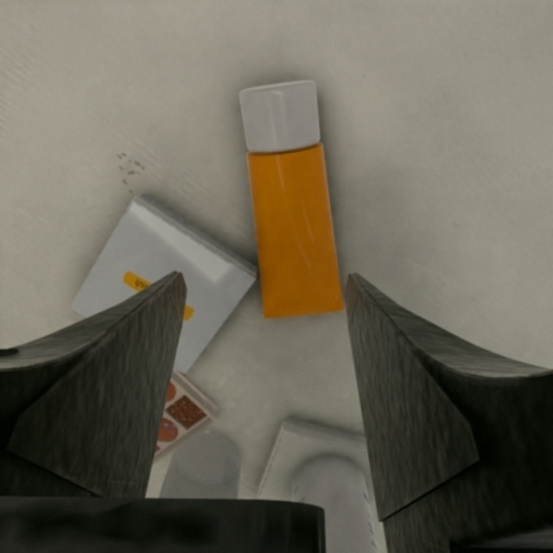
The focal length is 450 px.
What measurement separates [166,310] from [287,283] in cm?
10.8

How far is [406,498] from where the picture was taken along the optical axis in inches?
3.52

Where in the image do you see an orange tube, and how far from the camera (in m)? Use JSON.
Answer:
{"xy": [295, 197], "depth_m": 0.203}

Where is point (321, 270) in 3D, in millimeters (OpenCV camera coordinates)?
(23, -3, 227)

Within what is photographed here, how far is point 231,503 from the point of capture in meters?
0.027

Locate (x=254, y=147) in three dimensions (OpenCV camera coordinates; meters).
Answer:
(-0.010, -0.057, 0.197)

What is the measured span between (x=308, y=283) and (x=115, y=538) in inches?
8.10

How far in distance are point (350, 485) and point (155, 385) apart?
175mm

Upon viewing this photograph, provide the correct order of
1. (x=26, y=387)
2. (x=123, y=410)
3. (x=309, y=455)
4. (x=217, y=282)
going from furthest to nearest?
(x=309, y=455)
(x=217, y=282)
(x=123, y=410)
(x=26, y=387)

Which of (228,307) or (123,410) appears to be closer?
(123,410)

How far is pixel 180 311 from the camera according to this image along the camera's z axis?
5.69 inches

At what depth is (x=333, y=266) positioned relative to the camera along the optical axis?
0.229 meters

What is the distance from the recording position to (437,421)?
7.1 centimetres

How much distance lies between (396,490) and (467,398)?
0.149 feet

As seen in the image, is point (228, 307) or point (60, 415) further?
point (228, 307)

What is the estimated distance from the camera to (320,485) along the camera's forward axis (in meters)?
0.252

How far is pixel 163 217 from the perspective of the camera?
0.217 m

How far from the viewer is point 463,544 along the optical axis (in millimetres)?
67
